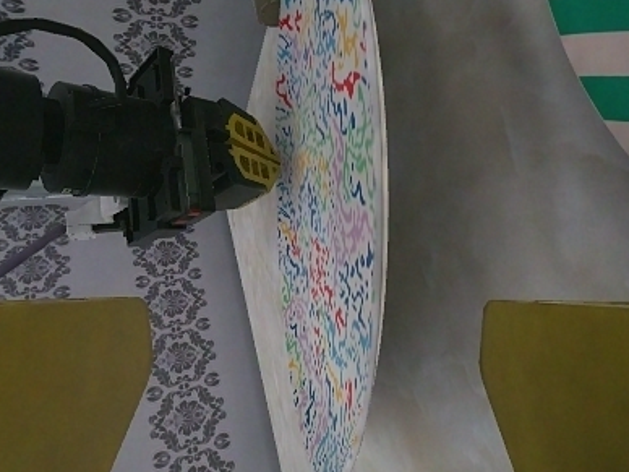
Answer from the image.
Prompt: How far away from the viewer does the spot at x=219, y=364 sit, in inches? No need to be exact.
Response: Around 20 inches

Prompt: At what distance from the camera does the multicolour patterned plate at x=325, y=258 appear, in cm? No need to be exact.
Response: Around 21 centimeters

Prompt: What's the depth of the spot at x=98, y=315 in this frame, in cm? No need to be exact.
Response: Around 7 centimeters

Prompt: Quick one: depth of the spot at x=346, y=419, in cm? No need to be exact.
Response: Around 17 centimeters

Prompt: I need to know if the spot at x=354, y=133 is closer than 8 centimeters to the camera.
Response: Nope

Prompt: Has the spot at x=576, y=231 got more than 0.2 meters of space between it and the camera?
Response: Nope

